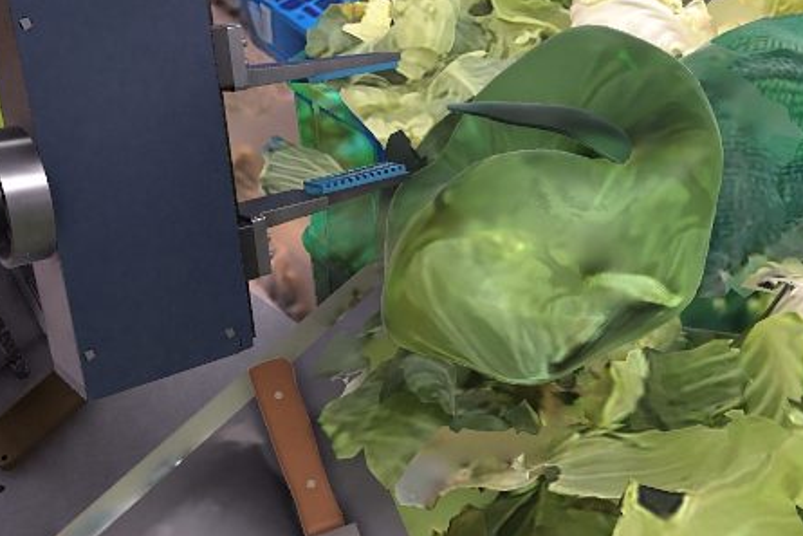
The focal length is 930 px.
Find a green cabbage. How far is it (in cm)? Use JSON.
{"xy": [531, 246], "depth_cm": 39.7}
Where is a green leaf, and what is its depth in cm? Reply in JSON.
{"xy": [535, 114], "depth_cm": 43.1}
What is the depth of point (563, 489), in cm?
40.1
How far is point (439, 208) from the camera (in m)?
0.408
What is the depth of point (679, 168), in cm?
40.5
